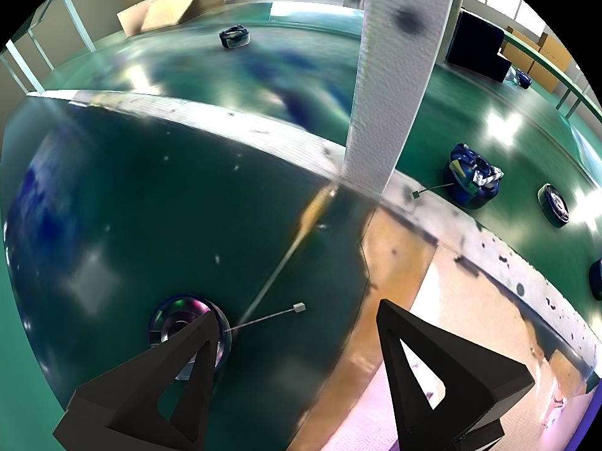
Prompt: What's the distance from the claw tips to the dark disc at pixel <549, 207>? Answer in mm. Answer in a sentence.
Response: The distance separating the dark disc at pixel <549, 207> from the fingertips is 368 mm.

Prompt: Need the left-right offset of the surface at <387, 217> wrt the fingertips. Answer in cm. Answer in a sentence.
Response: Laterally, the surface at <387, 217> lies away from the gripper tips by 8.3 cm right.

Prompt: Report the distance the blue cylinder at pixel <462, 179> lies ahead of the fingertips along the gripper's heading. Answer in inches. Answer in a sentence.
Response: Projected onto the approach axis, the distance from the fingertips to the blue cylinder at pixel <462, 179> comes to 4.1 in.

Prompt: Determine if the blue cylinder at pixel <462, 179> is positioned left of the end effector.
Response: no

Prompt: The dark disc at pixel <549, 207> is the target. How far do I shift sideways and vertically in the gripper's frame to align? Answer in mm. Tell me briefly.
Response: Shift 348 mm right and 51 mm up.

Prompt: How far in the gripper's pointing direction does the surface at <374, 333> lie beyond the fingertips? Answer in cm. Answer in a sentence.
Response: The gripper's remaining advance to be level with the surface at <374, 333> is 3.1 cm.

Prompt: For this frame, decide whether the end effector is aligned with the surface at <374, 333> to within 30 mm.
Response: no

